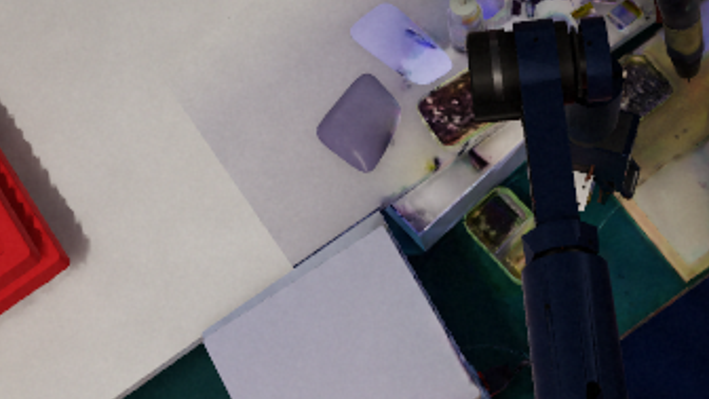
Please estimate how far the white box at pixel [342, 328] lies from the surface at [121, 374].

0.8 feet

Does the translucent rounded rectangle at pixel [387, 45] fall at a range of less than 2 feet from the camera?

No

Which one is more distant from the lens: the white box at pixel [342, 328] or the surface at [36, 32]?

The surface at [36, 32]

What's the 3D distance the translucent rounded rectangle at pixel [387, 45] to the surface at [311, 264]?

0.8 feet

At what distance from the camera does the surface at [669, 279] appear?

4.1 feet

